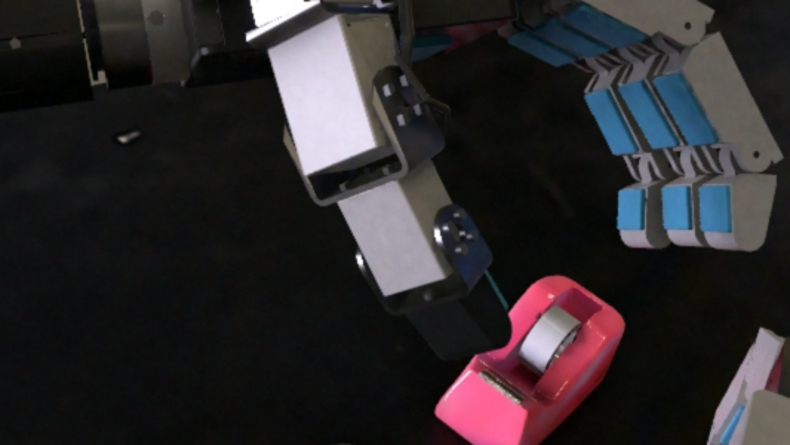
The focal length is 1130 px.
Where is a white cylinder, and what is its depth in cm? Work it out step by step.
Location: (553, 321)
Opposite edges: (526, 366), (568, 313)
Span in the image = sqrt((568 - 526)^2 + (366 - 313)^2) = 68 px
Physical span ≈ 3.5 cm
Distance from the camera = focal length * physical span / span in the image = 1130 * 3.5 / 68 = 58.2 cm
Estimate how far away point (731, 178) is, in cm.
44.5
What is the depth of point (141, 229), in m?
0.619
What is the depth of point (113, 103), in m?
0.691
